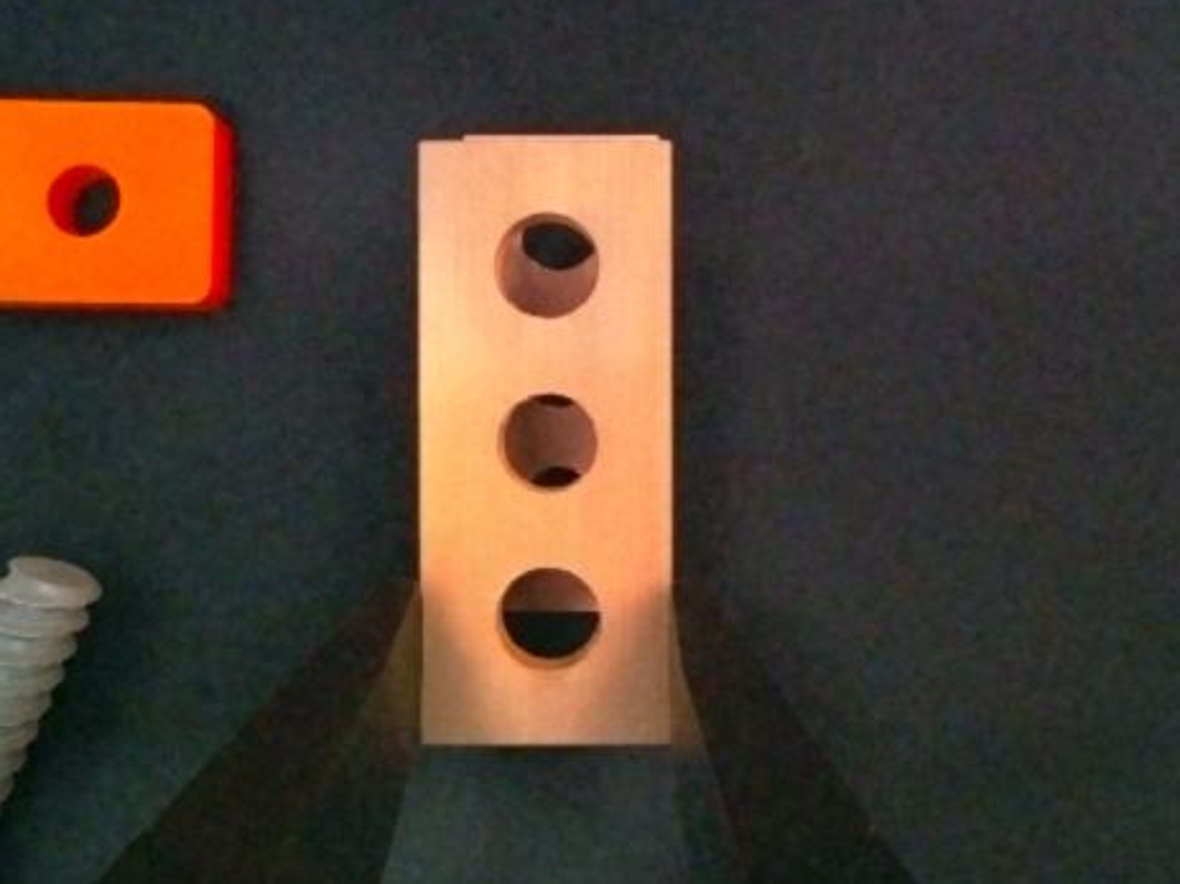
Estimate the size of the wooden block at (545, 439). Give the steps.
Real span: about 7.0 cm
Edge pixels: (545, 140), (545, 743)
Span in pixels = 743 - 140 = 603 px
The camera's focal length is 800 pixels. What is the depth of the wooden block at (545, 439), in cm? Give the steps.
Distance = focal length * real span / span in pixels = 800 * 7.0 / 603 = 9.3 cm
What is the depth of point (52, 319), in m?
0.124
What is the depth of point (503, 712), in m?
0.093
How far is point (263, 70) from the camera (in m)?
0.127
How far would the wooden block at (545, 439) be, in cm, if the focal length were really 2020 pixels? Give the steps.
Distance = focal length * real span / span in pixels = 2020 * 7.0 / 603 = 23.4 cm
